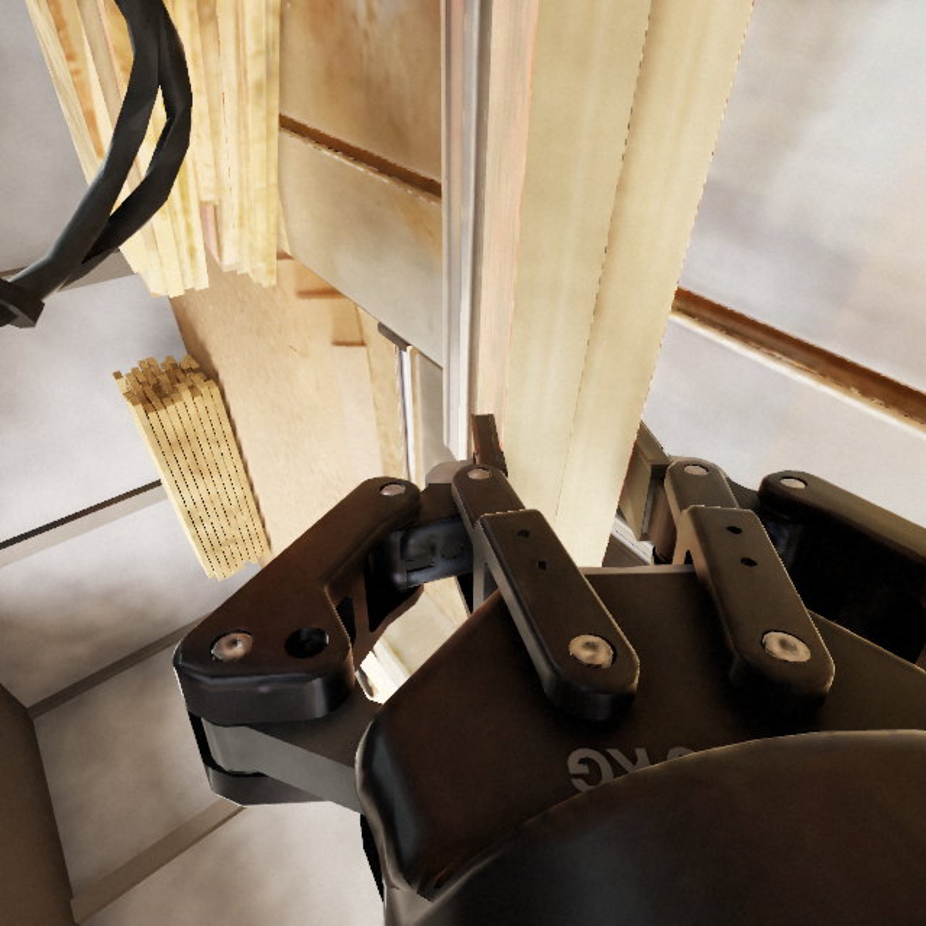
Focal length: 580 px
What's the along-axis gap between the gripper tips and the point at (823, 452)? Tell me briefly. Answer: Roughly 7.4 centimeters.
How far would my fingertips travel in a straight line to get to the point at (884, 44)? Answer in a sentence. Answer: The point at (884, 44) is 17.2 centimeters away.
Tell me whether the point at (880, 339) is left or right of the end effector. Tell me briefly. Answer: Right, no doubt.
